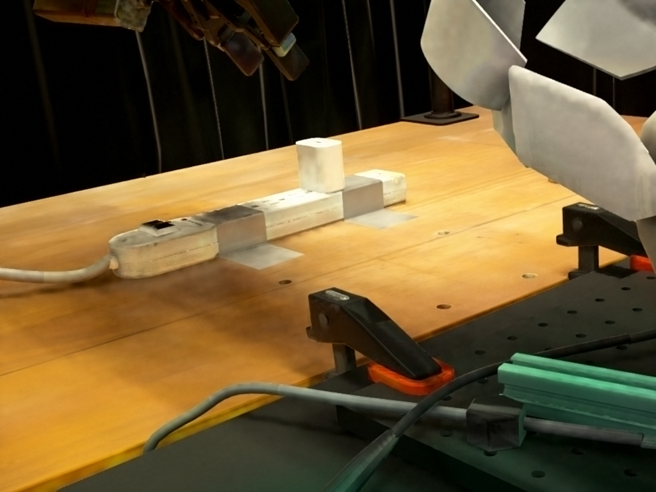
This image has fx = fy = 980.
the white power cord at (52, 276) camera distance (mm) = 738
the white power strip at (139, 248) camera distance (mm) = 746
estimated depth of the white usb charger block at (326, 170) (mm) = 848
